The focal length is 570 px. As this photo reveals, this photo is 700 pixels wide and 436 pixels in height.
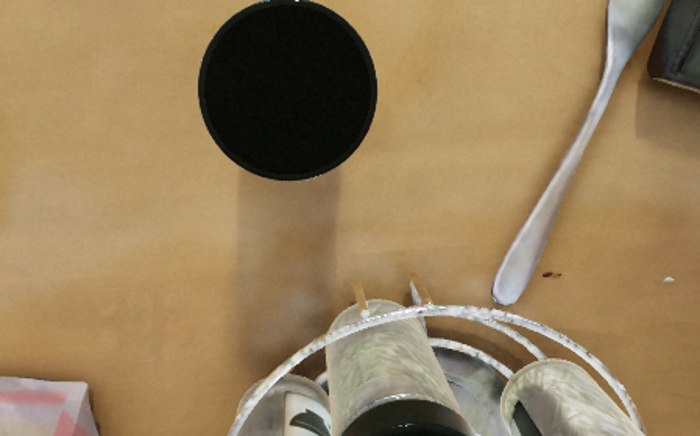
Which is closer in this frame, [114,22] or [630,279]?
[114,22]

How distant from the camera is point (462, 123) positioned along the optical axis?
23.7 cm

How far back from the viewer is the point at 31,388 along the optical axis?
0.243 metres

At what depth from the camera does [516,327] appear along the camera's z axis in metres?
0.263

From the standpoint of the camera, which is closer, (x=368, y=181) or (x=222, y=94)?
(x=222, y=94)

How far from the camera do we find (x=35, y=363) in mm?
250

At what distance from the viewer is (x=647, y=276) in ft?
0.857

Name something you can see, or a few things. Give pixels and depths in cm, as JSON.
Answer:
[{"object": "metal utensil", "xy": [625, 3], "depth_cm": 22.8}, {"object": "spice rack", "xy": [465, 310], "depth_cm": 20.7}]

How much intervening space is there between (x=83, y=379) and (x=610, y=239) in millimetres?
245

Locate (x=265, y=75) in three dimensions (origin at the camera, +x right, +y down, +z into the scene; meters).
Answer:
(-0.021, -0.035, 0.139)

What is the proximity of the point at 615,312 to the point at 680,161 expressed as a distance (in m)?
0.072

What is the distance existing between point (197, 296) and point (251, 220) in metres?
0.043

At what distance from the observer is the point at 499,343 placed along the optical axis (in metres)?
0.264

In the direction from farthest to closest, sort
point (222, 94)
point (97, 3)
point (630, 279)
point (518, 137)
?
point (630, 279) > point (518, 137) > point (97, 3) > point (222, 94)

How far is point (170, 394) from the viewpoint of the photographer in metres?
0.258

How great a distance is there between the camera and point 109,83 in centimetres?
22.2

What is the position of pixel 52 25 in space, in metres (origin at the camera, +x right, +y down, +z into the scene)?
(-0.116, -0.075, 0.215)

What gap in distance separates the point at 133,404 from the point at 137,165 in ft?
0.368
